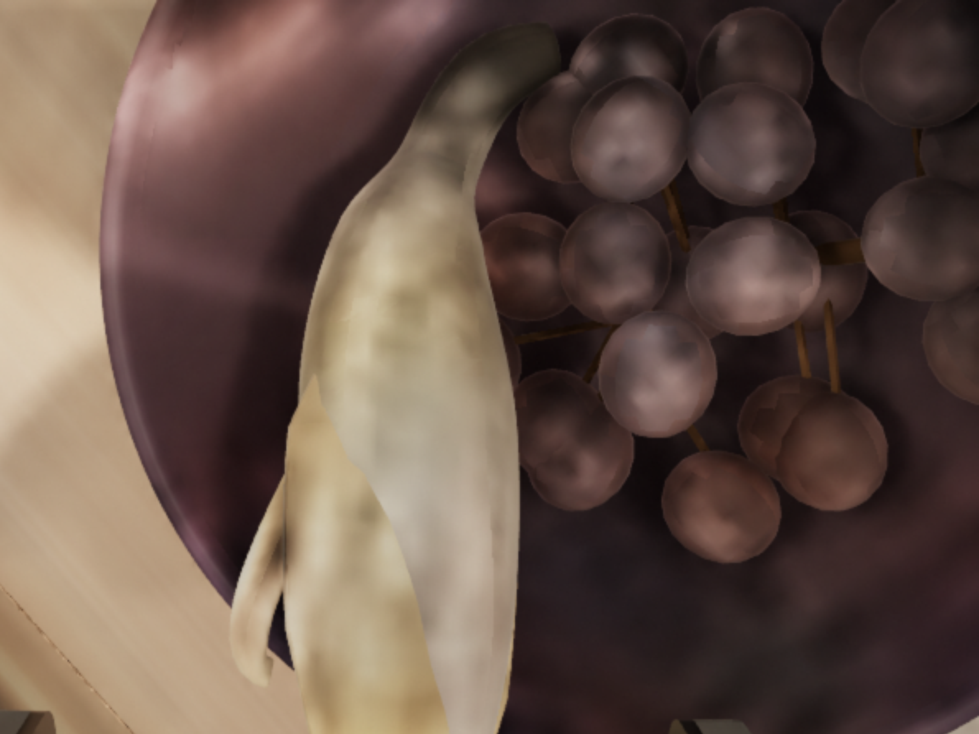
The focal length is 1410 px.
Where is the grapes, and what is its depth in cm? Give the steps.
Position in the image: (765, 267)
Edges: (728, 15), (728, 562)
Span in pixels = 562 − 15 = 547 px
Actual span ≈ 8.8 cm
Depth = focal length × actual span / span in pixels = 1410 × 8.8 / 547 = 22.7 cm
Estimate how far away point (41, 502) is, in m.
0.292
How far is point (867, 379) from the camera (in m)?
0.243
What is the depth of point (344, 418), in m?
0.206
